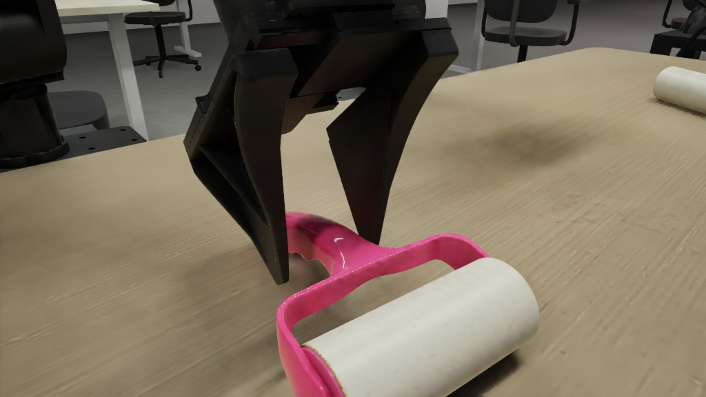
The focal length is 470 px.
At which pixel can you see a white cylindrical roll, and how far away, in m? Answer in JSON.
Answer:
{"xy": [430, 351], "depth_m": 0.172}

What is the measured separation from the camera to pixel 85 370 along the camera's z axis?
21.0 centimetres

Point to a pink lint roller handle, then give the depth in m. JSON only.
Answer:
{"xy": [347, 269], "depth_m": 0.209}

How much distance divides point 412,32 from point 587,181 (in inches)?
10.48

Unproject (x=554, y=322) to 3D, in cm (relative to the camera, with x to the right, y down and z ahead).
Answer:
(10.3, 6.4, 23.9)

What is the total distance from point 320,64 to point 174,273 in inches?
6.23

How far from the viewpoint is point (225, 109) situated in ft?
0.62

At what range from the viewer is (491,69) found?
0.79 meters

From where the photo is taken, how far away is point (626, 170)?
0.41 metres

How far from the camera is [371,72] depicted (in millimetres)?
224

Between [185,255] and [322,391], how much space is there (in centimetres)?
16.7

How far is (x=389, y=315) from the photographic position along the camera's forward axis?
18.1cm

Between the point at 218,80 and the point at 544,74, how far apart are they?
67.4 centimetres

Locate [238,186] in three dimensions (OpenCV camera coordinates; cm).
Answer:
(-5.4, -0.6, 22.1)

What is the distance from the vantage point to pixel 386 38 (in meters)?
0.19

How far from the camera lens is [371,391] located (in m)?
0.16

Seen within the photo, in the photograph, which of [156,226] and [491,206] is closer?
[156,226]

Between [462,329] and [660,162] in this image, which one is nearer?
[462,329]

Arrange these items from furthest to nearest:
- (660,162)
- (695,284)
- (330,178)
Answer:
(660,162) > (330,178) > (695,284)
